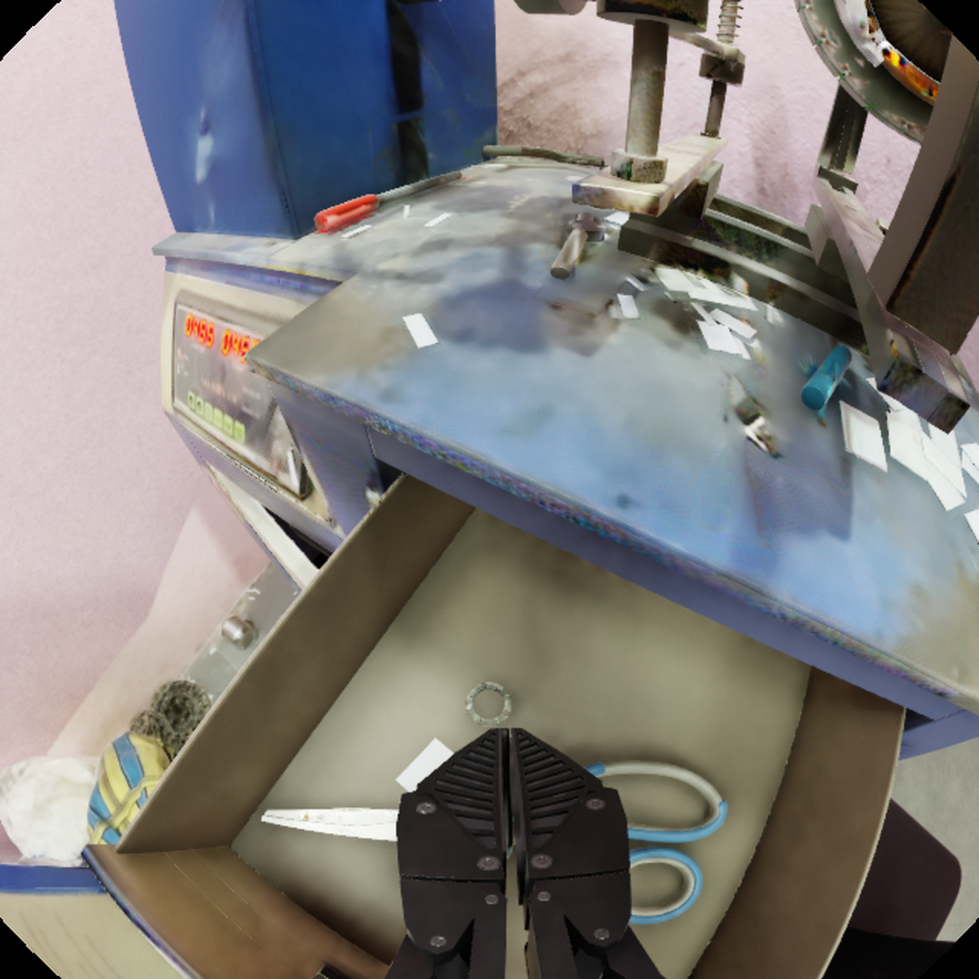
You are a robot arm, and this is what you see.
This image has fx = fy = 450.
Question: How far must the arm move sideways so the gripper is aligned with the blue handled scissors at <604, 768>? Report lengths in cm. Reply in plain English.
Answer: Compared with the fingertips, the blue handled scissors at <604, 768> sits off to the side by 4 cm to the right.

